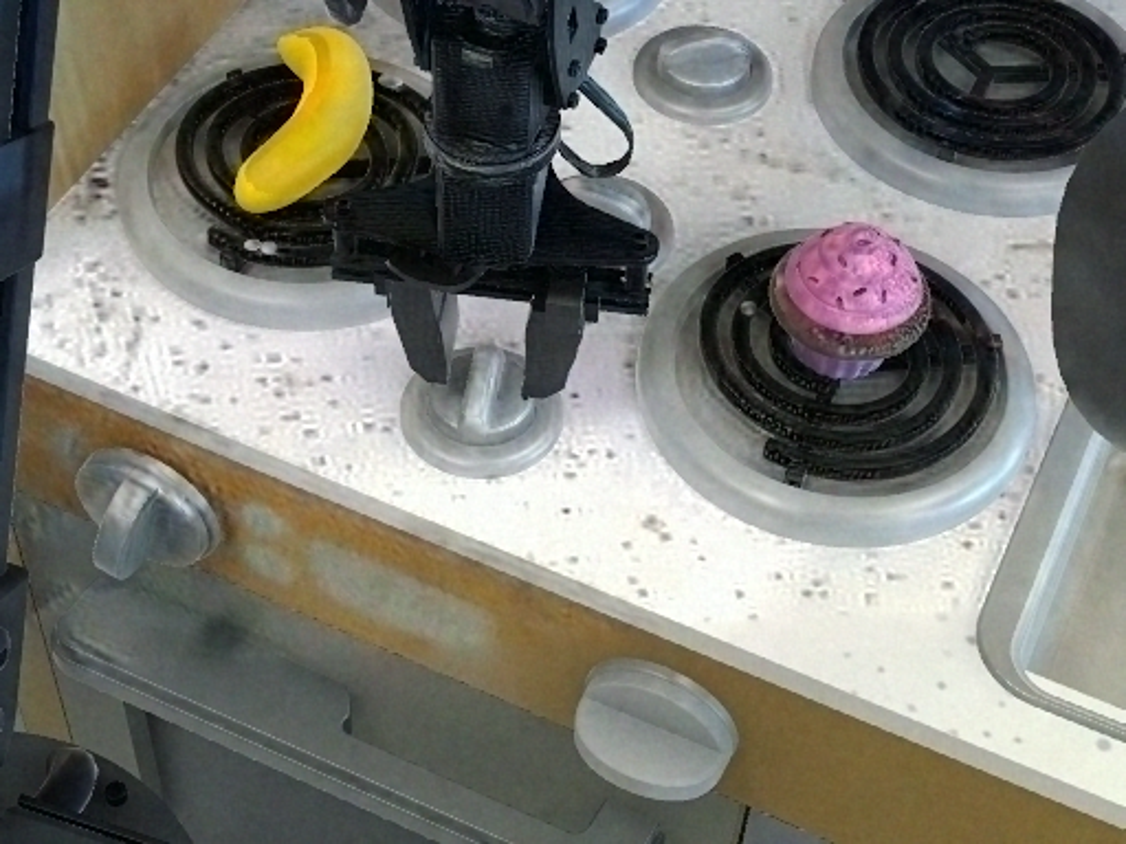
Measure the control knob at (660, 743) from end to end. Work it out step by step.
Physical size ≈ 5.2 cm
Endpoints: (578, 702), (720, 773)
Size in the image = √((720 - 578)² + (773 - 702)²) = 159 px
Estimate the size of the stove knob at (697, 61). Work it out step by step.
Physical size ≈ 3.6 cm
Endpoints: (657, 57), (749, 67)
Size in the image = √((749 - 657)² + (67 - 57)²) = 93 px
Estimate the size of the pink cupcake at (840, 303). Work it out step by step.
Physical size ≈ 4.6 cm
Endpoints: (789, 334), (914, 259)
Size in the image = √((914 - 789)² + (334 - 259)²) = 146 px
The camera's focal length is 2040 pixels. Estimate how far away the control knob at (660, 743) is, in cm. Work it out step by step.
Depth = focal length × physical size / size in the image = 2040 × 5.2 / 159 = 66.7 cm
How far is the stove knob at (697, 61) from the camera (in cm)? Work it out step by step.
Depth = focal length × physical size / size in the image = 2040 × 3.6 / 93 = 79.0 cm
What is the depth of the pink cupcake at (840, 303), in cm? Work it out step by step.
Depth = focal length × physical size / size in the image = 2040 × 4.6 / 146 = 64.3 cm
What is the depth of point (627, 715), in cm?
67.0
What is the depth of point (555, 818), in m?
0.77
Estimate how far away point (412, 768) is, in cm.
74.1
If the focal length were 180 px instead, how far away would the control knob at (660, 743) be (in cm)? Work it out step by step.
Depth = focal length × physical size / size in the image = 180 × 5.2 / 159 = 5.9 cm
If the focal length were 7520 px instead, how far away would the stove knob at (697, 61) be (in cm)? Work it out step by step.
Depth = focal length × physical size / size in the image = 7520 × 3.6 / 93 = 291.1 cm
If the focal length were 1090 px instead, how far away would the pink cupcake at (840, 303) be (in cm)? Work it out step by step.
Depth = focal length × physical size / size in the image = 1090 × 4.6 / 146 = 34.3 cm
